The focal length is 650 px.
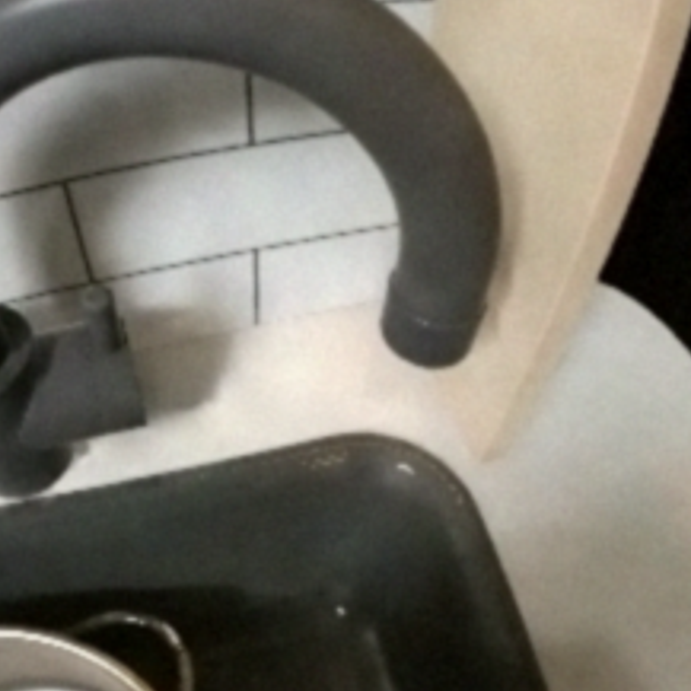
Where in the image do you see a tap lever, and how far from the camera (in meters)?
(119, 367), 0.153 meters

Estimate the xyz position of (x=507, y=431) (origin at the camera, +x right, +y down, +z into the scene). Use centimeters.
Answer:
(4.6, 2.3, 17.9)

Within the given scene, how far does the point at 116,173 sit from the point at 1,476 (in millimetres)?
87

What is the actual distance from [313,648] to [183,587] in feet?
0.169

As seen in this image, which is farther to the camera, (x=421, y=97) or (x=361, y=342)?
(x=361, y=342)

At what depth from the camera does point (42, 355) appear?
5.89 inches

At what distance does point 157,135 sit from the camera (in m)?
0.150

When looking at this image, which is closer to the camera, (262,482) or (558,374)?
(262,482)

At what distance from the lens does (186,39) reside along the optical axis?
0.080 metres

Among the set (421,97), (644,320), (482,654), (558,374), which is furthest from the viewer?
(644,320)

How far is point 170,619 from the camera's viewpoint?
200 millimetres

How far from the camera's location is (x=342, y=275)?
0.701 ft

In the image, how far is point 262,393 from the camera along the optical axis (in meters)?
0.200

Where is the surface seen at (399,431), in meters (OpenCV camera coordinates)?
(0.017, 0.025, 0.196)

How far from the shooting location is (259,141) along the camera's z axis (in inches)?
6.42

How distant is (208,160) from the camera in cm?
16.2

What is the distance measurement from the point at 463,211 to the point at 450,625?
0.119 m

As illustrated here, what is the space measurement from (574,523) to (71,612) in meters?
0.159
